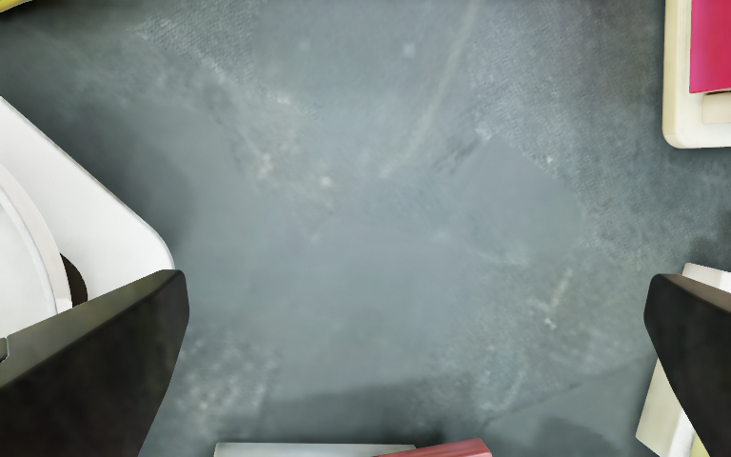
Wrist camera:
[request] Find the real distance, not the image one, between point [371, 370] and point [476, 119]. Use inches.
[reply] 3.8
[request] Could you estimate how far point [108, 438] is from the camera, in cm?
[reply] 8.3
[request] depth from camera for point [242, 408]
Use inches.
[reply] 8.0
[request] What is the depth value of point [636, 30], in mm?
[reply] 208
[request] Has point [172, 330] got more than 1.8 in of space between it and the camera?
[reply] Yes
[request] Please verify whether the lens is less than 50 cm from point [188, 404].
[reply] Yes
